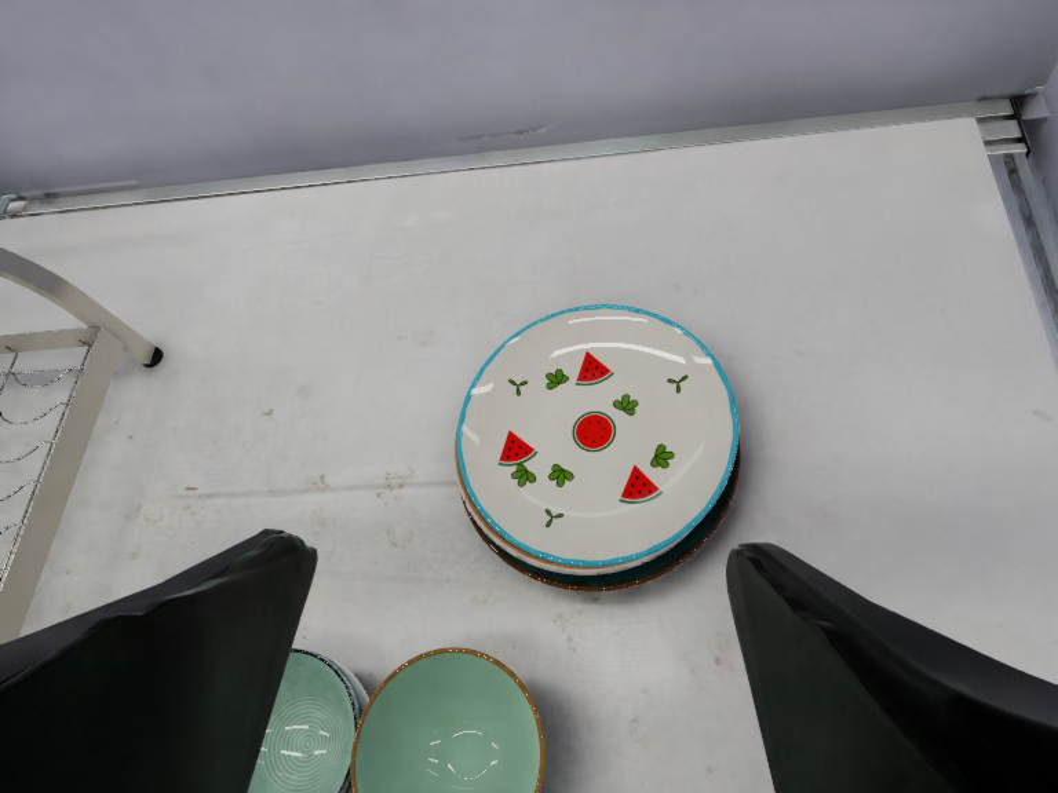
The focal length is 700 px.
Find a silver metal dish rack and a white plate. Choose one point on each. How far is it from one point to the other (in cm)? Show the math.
Silver metal dish rack: pixel (90, 311), depth ≈ 62.6 cm
White plate: pixel (615, 466), depth ≈ 51.2 cm
Gap across the image ≈ 47.3 cm
Depth gap = 62.6 − 51.2 = 11.4 cm
Straight-line distance = √(gap across the image² + depth gap²) = √(47.3² + 11.4²) = 48.7 cm
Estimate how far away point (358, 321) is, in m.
0.68
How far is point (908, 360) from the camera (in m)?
0.55
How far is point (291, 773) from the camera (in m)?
0.48
